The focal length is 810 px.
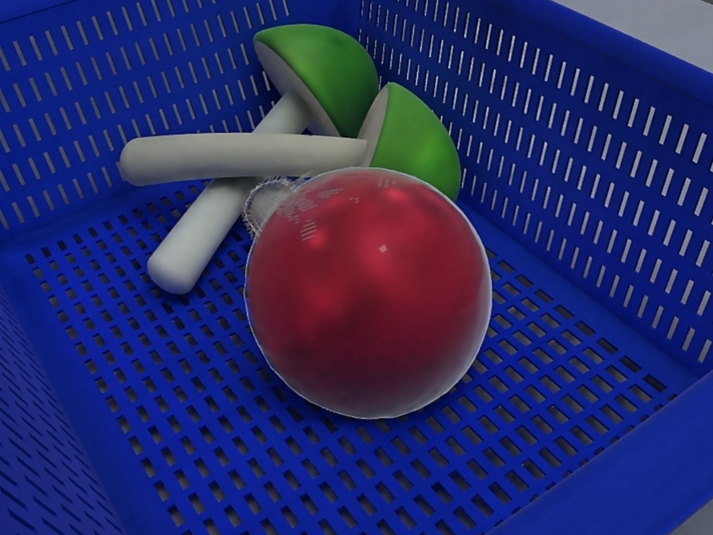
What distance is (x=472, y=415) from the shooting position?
28.9cm

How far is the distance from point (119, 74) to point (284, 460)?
8.23 inches

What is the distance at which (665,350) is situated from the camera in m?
0.30

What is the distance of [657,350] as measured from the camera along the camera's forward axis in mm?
302

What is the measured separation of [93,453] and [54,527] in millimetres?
93

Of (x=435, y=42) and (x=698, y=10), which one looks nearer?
(x=435, y=42)

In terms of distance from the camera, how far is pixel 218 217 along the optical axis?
0.36 metres

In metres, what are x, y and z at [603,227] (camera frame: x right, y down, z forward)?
(0.096, -0.016, 0.309)

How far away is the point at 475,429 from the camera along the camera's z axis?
28.5 centimetres

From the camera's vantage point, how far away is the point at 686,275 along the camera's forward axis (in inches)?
11.11

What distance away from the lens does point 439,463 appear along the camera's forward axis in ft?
0.93

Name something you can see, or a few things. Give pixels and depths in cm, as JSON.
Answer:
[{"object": "red mushroom", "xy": [327, 307], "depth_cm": 25.5}]

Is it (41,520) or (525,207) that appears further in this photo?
(525,207)

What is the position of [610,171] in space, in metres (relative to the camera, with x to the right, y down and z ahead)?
(0.096, -0.036, 0.299)

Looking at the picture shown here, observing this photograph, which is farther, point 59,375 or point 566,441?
point 59,375

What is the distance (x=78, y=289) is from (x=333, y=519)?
6.54 inches

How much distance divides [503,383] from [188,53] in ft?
0.74

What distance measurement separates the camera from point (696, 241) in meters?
0.28
